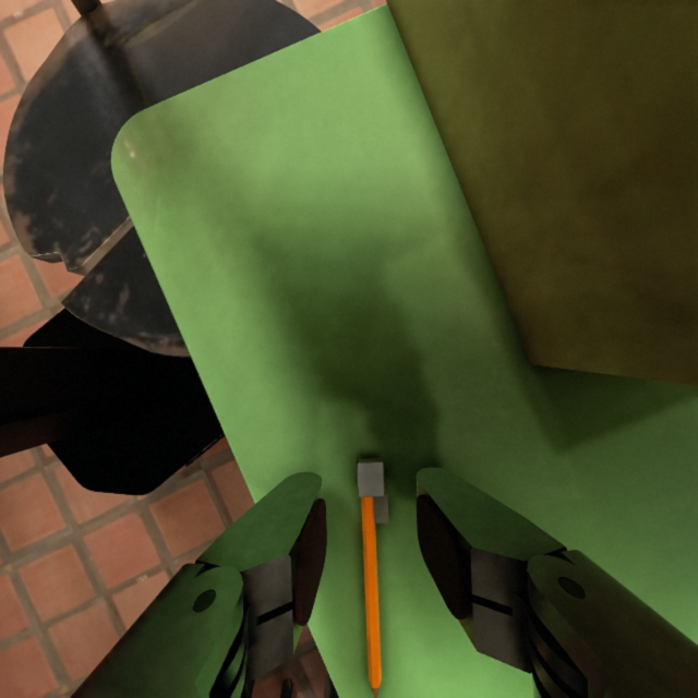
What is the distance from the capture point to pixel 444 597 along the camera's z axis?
79mm

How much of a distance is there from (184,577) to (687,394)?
10.40 inches

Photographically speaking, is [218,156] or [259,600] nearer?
[259,600]

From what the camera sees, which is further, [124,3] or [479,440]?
[124,3]

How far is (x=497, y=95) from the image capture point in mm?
89

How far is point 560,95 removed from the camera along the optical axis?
0.232 feet

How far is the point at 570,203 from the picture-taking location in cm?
7.9

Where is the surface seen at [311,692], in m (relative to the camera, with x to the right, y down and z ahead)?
(-0.144, 1.315, 0.807)

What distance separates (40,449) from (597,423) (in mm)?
1552

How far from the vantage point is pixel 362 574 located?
12.7 cm

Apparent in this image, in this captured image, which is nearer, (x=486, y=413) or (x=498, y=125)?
(x=498, y=125)

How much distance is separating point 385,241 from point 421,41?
4.17 inches

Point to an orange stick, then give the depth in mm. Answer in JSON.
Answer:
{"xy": [377, 502], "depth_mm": 122}

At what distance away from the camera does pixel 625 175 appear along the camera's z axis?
0.209 feet

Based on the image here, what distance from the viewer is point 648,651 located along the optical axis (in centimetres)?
4.2

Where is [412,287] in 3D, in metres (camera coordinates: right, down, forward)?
(0.039, -0.038, 0.129)

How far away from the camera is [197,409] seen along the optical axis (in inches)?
21.67

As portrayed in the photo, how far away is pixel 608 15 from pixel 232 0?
28.5 cm
